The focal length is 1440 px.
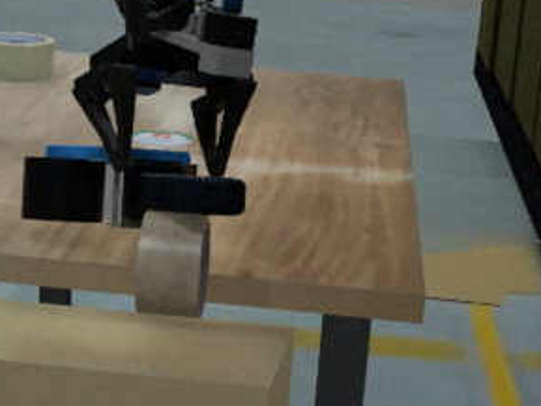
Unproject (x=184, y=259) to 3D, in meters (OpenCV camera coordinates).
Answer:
(-0.065, 0.042, 1.076)

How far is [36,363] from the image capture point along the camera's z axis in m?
0.988

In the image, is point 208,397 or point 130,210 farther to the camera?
point 130,210

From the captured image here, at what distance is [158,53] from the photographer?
3.628 feet

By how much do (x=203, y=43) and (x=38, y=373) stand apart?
0.270 meters

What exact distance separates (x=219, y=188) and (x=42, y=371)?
0.193 meters

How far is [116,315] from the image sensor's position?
1090 mm

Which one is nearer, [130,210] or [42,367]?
[42,367]

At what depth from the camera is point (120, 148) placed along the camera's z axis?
42.86 inches

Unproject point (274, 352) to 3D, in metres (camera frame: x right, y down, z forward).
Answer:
(0.003, 0.108, 1.042)

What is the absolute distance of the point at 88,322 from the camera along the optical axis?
1.070 meters

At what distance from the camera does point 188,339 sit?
105.3cm

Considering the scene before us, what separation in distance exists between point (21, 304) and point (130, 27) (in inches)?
9.18

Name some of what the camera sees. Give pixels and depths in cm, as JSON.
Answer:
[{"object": "beige tape roll", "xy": [167, 261], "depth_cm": 107.6}, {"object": "cream tape roll", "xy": [2, 53], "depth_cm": 181.6}]

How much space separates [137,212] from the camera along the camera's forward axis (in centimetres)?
113.6

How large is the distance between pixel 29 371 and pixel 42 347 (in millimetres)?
31

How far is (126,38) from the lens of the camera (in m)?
1.088
